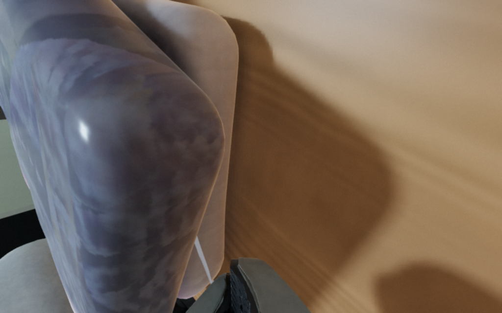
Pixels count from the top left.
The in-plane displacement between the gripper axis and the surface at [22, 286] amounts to 237 mm left and 165 mm down.
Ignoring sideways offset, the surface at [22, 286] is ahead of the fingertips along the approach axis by 122 mm.
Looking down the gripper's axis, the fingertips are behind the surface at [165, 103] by 6 mm.
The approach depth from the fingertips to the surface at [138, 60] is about 24 mm.
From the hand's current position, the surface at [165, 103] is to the left.
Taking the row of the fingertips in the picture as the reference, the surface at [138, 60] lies above it.
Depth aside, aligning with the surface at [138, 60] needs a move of 34 mm left and 82 mm up.
